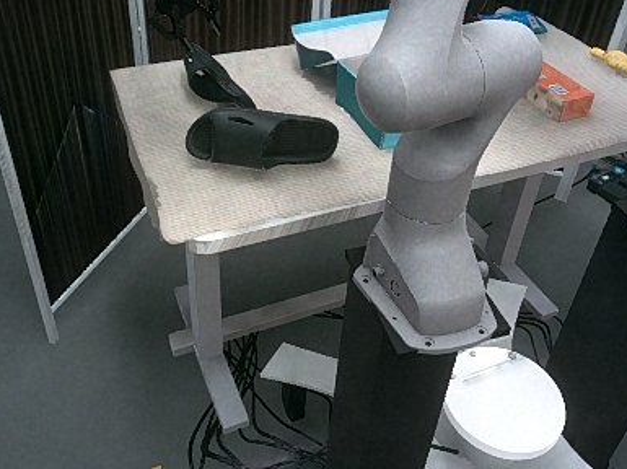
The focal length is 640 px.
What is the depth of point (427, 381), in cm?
104.1
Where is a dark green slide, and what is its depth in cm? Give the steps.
Location: (246, 149)
Opposite edges: (187, 130), (335, 150)
Size in pixels = √((335 − 187)² + (150 − 130)²) = 149 px
Actual size ≈ 27.1 cm
Depth = focal length × actual size ÷ size in pixels = 640 × 27.1 ÷ 149 = 116.4 cm
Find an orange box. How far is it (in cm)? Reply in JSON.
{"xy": [565, 106], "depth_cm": 134.1}
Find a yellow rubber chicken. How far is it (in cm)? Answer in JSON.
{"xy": [626, 64], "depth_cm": 154.6}
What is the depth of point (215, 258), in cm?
146.7
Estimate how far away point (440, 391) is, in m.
1.071
